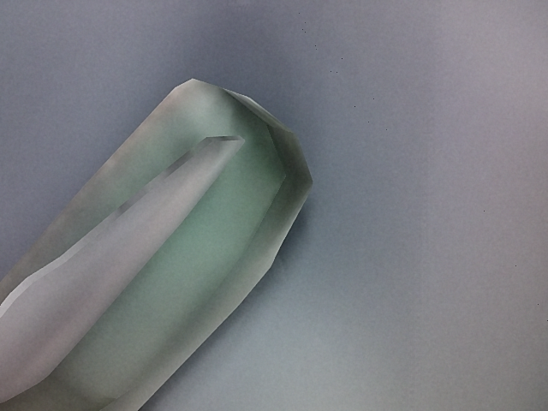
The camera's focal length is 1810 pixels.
I want to know how far the spot at pixel x=516, y=231 is from the spot at pixel x=291, y=376. Use inches. Answer in a sentence.
The distance separating the spot at pixel x=516, y=231 and the spot at pixel x=291, y=376 is roughly 3.5in.
what depth is the spot at pixel x=316, y=243 at
Use inches. Answer in a sentence.
Measured from the camera, the spot at pixel x=316, y=243 is 22.4in away.
What depth does the camera see the spot at pixel x=60, y=253 at in inches? Answer in a sentence.
Measured from the camera, the spot at pixel x=60, y=253 is 19.6in away.
How far is the spot at pixel x=461, y=40 located from the spot at pixel x=316, y=243 in inches? Answer in a sentence.
Measured in 3D, the distance from the spot at pixel x=461, y=40 to the spot at pixel x=316, y=243 is 3.7in.
